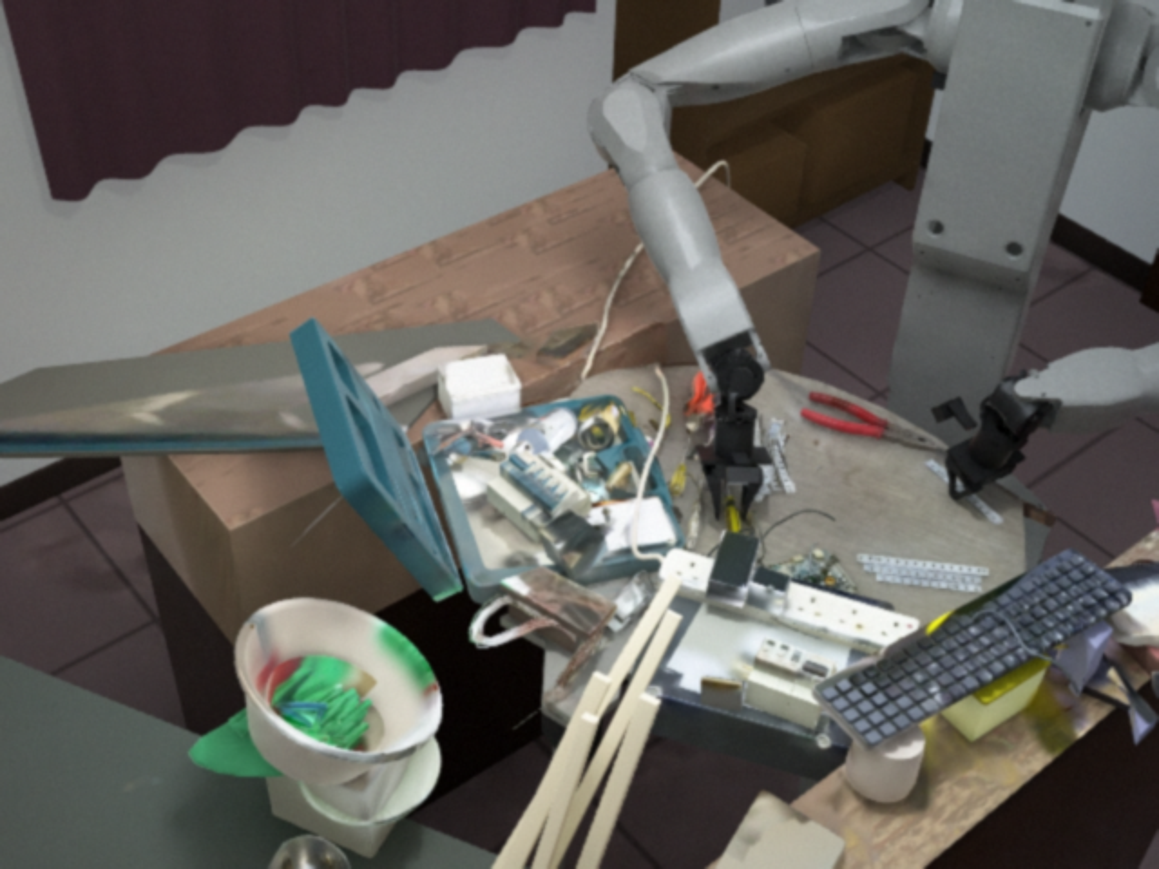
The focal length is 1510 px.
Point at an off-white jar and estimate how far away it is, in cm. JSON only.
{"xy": [890, 761], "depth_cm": 166.4}
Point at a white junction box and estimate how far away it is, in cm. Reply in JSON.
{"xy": [460, 386], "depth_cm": 228.3}
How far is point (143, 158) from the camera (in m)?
3.081
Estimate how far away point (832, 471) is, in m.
2.300
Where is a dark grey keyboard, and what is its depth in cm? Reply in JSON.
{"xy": [931, 658], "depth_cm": 174.3}
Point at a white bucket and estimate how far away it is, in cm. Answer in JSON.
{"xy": [294, 667], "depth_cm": 199.0}
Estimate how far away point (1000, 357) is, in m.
2.435
